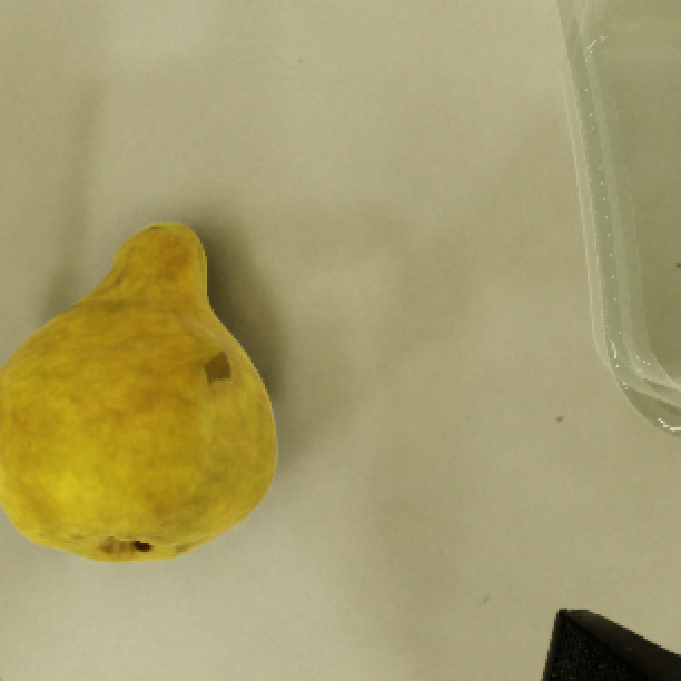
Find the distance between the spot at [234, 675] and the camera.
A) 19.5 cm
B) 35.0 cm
A

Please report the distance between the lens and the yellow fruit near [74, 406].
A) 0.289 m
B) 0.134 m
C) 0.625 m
B

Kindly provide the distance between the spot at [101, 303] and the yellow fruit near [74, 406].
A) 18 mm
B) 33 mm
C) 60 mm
B

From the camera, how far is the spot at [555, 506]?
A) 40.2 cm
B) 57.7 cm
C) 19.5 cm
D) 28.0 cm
C

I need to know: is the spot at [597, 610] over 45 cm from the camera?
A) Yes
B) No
B

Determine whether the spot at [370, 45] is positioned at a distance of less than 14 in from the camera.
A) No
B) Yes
B

